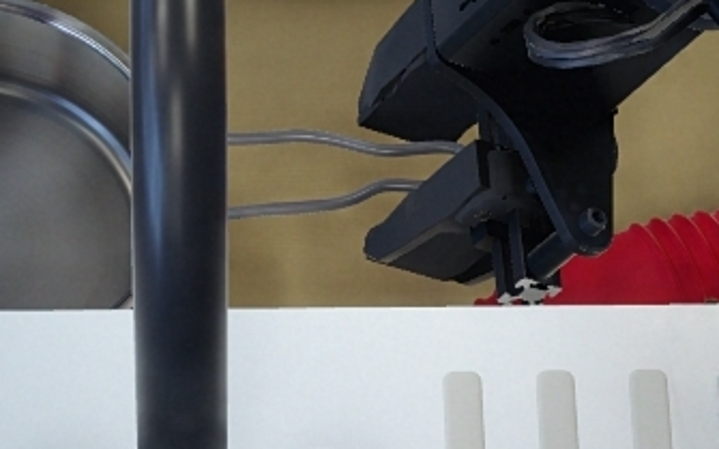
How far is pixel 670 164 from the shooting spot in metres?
0.994

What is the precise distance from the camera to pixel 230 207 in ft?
3.101

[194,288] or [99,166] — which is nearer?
[194,288]

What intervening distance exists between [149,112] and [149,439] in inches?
2.79

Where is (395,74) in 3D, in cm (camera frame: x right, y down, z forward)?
(0.8, -3.3, 94.8)

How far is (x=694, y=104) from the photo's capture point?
1003 millimetres

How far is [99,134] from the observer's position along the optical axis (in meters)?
0.983

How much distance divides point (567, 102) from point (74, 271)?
4.95 inches

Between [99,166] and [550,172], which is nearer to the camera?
[550,172]

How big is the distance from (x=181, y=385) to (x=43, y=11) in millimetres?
245

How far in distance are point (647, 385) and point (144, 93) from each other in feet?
0.550

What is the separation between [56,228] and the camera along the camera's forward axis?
0.970 metres

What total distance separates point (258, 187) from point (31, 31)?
6.2 centimetres

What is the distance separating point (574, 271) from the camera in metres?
0.960

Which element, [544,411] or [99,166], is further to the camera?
[99,166]

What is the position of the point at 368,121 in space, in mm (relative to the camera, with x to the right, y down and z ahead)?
(2, -23, 962)

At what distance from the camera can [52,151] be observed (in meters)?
0.981

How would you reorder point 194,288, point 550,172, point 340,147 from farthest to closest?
point 340,147 → point 550,172 → point 194,288

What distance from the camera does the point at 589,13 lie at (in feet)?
2.876

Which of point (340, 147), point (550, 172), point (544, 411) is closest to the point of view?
point (544, 411)

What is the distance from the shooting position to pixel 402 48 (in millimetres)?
949

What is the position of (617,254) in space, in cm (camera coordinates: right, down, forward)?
(5.7, 0.7, 96.2)

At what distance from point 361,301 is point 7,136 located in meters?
0.089
